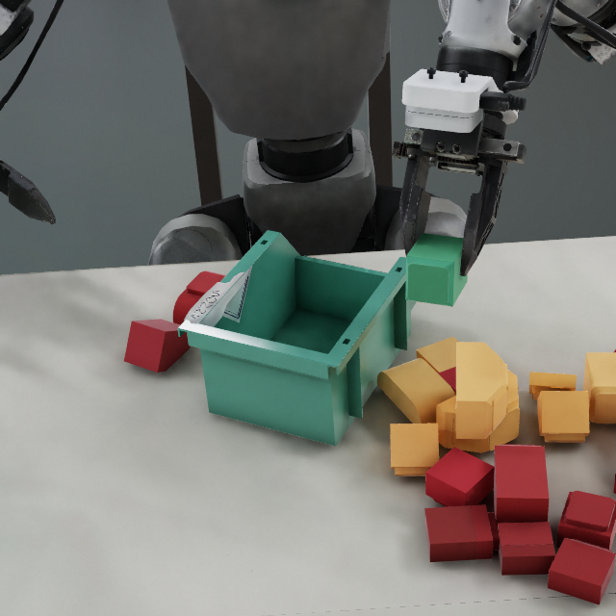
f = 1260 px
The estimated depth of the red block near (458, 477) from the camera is 800 millimetres.
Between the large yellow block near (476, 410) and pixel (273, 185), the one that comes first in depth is the large yellow block near (476, 410).
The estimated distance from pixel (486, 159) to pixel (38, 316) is 405 millimetres.
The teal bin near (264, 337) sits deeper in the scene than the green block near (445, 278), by 163 millimetres.
